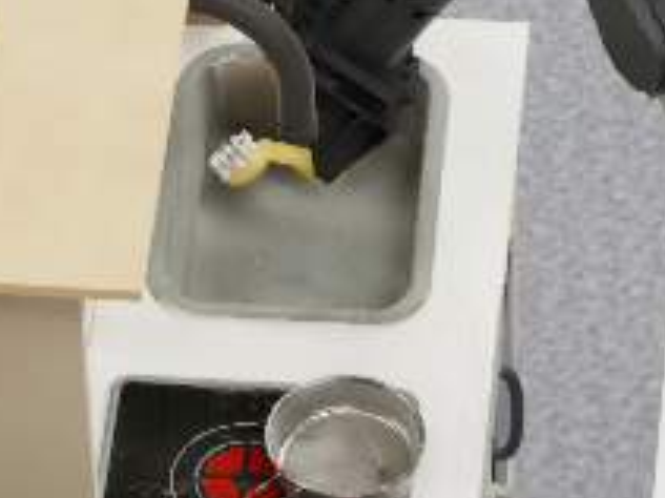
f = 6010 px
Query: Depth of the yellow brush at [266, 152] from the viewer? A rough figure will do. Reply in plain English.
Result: Estimated at 4.0 m.
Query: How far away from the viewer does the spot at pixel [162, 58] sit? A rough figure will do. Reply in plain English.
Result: That's 3.4 m.
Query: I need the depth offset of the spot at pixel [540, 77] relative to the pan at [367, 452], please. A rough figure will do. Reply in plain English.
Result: The spot at pixel [540, 77] is farther by 1.1 m.
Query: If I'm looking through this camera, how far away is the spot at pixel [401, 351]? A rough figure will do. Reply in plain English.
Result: 3.8 m or so.
